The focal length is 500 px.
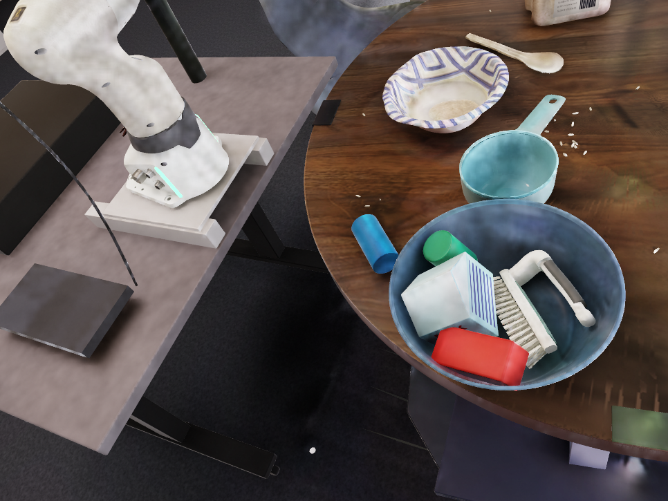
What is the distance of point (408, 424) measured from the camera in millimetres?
1474

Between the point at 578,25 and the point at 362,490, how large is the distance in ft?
4.107

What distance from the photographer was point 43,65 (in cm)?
70.0

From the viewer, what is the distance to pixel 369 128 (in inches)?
25.52

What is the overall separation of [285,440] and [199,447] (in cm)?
25.8

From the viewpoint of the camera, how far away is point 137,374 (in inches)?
32.73

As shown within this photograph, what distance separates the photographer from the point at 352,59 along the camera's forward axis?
1.909m

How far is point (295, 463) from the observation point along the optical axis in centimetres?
150.2

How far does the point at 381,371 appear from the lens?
5.269 feet

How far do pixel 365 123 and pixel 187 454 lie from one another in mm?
1378

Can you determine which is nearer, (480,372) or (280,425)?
(480,372)

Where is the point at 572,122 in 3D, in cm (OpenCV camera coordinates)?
(26.6, -14.1, 55.3)

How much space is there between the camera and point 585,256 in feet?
1.315

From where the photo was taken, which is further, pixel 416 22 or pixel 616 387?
pixel 416 22

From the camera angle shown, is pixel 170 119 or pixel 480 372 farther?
pixel 170 119

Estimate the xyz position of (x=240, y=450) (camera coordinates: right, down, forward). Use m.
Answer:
(-0.273, 0.593, 1.459)

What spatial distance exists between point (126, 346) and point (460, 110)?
0.668 meters
